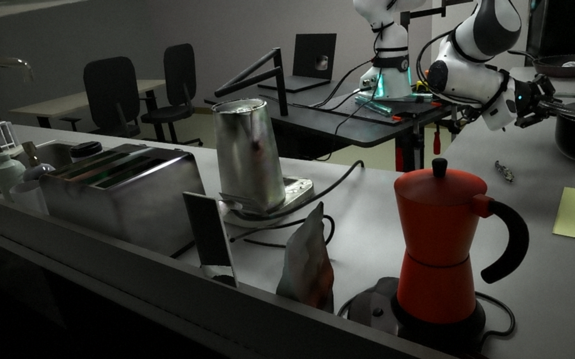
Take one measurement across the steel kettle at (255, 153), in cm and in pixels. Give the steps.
Physical size ≈ 12.9 cm
Edges: (217, 161), (277, 150)
Size in pixels = √((277 - 217)² + (161 - 150)²) = 61 px
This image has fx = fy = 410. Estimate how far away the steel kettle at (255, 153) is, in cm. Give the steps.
Depth = focal length · physical size / size in pixels = 410 · 12.9 / 61 = 86.7 cm
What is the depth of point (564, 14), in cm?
194.1
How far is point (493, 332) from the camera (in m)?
0.54
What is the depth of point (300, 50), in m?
2.29
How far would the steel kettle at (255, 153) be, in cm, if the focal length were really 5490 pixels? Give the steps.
Depth = focal length · physical size / size in pixels = 5490 · 12.9 / 61 = 1161.0 cm
